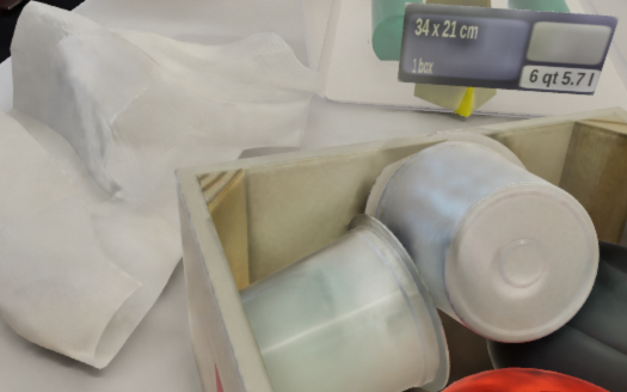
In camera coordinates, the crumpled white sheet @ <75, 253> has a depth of 214 millimeters.
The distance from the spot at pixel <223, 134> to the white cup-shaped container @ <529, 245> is 141 millimeters.
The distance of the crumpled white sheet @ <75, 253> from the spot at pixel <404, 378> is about 98 millimeters.
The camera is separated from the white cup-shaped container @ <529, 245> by 165 millimeters.
